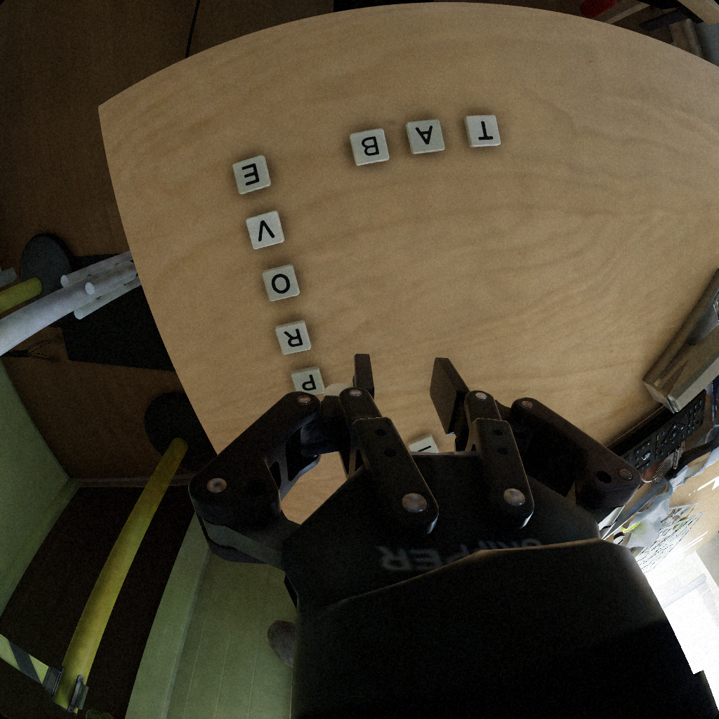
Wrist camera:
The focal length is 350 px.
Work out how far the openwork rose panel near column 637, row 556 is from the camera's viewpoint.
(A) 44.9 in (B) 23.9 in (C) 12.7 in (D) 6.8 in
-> (C) 12.7 in
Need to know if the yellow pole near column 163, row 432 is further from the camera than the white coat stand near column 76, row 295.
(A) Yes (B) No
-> (A) Yes
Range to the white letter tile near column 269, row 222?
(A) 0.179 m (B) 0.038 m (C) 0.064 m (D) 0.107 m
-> (A) 0.179 m
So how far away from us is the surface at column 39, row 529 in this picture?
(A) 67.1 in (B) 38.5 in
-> (B) 38.5 in
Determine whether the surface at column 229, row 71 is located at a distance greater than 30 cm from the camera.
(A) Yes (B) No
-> (B) No
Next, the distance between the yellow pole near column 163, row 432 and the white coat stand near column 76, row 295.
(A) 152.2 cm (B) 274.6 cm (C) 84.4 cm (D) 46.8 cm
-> (C) 84.4 cm
